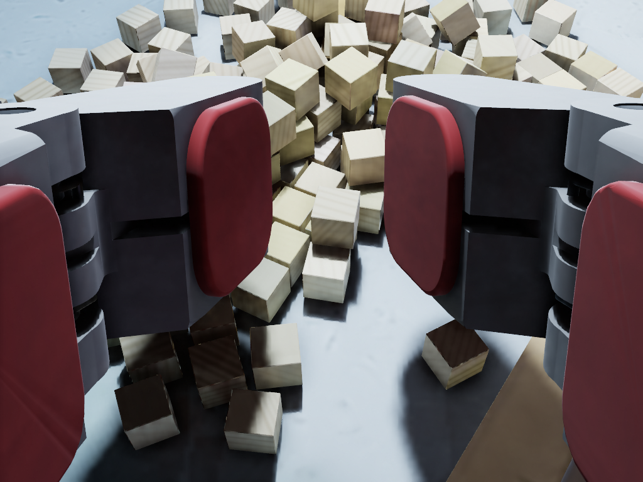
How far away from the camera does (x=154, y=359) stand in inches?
5.84

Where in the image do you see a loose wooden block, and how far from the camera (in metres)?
[272,355], 0.148 metres

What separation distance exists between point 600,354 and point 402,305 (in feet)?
0.338

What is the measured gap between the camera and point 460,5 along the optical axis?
0.209 metres

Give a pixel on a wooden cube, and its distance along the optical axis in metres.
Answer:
(341,219), 0.159 metres

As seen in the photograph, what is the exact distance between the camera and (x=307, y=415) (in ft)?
0.498

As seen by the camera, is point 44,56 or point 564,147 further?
point 44,56

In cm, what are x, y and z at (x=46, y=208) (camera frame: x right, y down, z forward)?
(-2.6, -0.3, 6.7)

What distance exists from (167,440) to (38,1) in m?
0.178

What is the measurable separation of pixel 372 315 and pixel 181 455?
0.176 ft

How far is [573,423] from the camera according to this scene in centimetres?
7.3

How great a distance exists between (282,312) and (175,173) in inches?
2.91

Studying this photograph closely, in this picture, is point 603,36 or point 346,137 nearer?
point 346,137

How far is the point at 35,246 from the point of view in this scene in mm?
65

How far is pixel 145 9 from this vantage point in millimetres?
228

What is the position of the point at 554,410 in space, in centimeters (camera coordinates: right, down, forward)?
(4.8, 3.5, 14.3)

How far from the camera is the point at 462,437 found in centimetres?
14.8

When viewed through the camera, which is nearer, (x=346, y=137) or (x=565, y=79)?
(x=346, y=137)

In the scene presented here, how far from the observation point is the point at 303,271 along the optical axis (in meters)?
0.162
